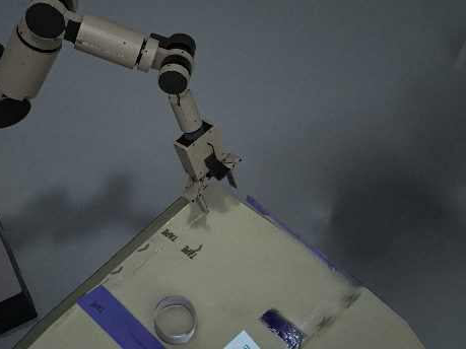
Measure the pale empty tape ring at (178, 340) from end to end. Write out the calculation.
Physical size ≈ 9.6 cm
Edge pixels: (175, 295), (175, 344)
Size in pixels = 344 - 295 = 49 px
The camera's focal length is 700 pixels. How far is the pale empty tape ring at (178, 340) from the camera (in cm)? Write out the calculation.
Distance = focal length * physical size / size in pixels = 700 * 9.6 / 49 = 137.1 cm
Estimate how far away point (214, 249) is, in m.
1.506
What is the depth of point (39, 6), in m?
1.229
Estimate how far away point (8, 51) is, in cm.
135.5
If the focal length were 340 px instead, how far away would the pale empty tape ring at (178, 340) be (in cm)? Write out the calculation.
Distance = focal length * physical size / size in pixels = 340 * 9.6 / 49 = 66.6 cm
